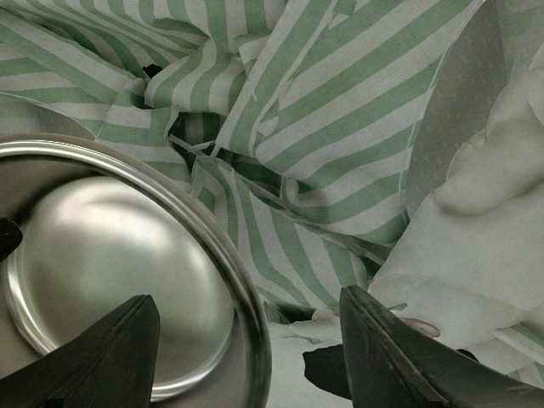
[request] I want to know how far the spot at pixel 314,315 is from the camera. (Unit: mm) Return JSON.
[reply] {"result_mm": 287}
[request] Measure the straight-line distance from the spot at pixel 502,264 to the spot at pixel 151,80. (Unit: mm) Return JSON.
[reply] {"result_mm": 176}
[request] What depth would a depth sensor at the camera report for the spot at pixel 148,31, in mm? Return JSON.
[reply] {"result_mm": 266}
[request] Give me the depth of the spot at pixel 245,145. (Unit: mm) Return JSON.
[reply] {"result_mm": 245}
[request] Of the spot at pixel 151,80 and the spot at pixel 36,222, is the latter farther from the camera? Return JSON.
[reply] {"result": false}
